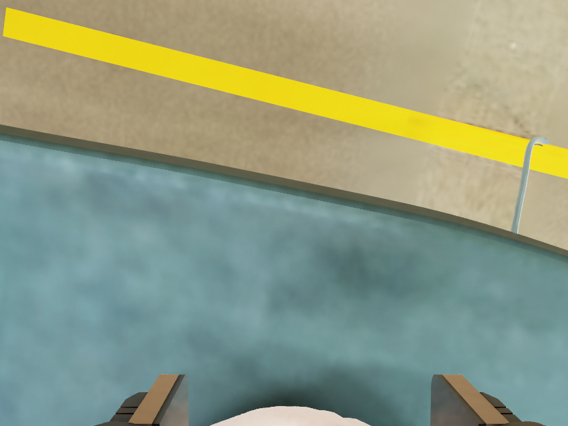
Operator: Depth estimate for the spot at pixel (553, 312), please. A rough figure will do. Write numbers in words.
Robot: twenty-four centimetres
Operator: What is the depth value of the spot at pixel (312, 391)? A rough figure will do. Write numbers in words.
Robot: twenty-four centimetres
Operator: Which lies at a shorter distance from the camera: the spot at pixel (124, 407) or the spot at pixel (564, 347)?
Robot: the spot at pixel (124, 407)
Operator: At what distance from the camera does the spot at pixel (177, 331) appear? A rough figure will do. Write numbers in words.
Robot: twenty-three centimetres
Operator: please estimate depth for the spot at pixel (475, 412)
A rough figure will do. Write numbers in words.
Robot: thirteen centimetres
